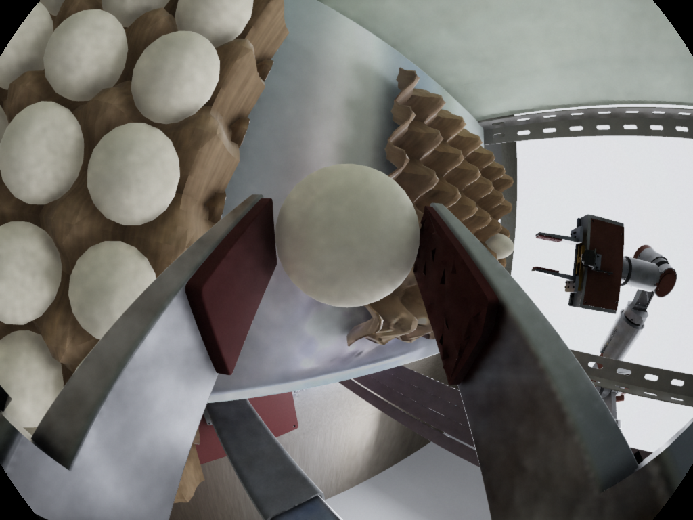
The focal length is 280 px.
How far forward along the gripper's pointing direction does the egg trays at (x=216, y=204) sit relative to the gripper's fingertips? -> 6 centimetres or so.
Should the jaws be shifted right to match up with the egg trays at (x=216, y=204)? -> no
